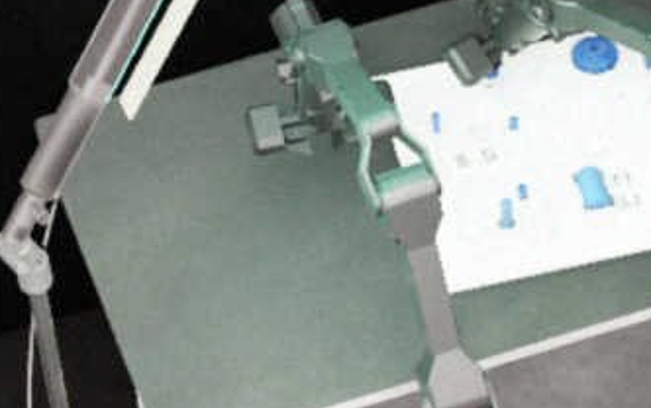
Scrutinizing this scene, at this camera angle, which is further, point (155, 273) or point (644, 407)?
point (644, 407)

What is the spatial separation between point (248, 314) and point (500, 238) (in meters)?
0.337

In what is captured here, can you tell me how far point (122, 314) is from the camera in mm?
4378

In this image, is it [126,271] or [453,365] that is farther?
[126,271]

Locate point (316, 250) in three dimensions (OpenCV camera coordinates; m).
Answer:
(-0.011, 0.059, 4.431)

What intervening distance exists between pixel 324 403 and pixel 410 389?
0.112m

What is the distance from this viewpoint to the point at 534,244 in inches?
173.60

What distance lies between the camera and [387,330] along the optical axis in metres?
4.338

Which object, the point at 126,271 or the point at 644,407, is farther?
the point at 644,407

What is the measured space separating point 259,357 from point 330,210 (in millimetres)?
254

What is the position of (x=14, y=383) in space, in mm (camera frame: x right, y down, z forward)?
(-485, 280, 5406)

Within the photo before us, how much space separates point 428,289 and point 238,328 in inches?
15.08

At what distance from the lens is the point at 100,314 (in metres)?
5.483

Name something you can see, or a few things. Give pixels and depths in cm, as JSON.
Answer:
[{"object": "light stand", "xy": [36, 269], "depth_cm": 384.6}]

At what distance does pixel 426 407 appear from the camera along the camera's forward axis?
409.1 cm

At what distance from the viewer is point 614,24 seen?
166.91 inches

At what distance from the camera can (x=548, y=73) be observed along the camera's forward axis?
4.602 m

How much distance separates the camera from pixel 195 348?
4.336 metres
